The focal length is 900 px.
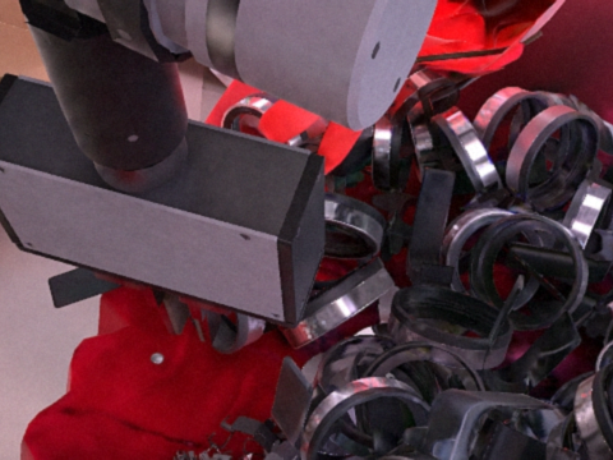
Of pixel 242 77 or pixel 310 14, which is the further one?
pixel 242 77

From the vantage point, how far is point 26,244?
42.8cm

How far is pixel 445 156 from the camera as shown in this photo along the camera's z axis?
638mm

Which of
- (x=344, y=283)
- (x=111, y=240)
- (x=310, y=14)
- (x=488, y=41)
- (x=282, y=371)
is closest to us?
(x=310, y=14)

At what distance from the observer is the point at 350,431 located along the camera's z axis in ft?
1.568

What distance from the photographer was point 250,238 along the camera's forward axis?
0.348m

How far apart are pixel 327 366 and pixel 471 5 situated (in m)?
0.397

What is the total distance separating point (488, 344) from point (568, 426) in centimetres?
6.7

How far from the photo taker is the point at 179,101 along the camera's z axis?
12.91 inches

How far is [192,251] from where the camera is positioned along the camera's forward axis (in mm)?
376

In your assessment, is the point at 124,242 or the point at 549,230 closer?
the point at 124,242

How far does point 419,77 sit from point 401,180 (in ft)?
0.291

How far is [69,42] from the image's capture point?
275mm

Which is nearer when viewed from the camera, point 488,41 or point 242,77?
point 242,77

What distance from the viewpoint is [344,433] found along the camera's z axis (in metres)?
0.482

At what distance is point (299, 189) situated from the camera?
355 millimetres

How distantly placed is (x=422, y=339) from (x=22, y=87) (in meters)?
0.248

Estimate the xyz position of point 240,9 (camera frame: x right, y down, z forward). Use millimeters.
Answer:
(-15, -52, 212)

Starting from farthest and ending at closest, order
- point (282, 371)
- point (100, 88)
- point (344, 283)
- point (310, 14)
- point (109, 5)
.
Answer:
point (344, 283) > point (282, 371) > point (100, 88) > point (109, 5) > point (310, 14)

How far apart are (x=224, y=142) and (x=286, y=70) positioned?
153mm

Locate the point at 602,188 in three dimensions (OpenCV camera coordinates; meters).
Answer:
(0.200, -0.028, 0.600)

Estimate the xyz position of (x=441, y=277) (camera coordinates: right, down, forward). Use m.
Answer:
(0.084, 0.030, 0.558)

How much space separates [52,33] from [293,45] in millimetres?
98
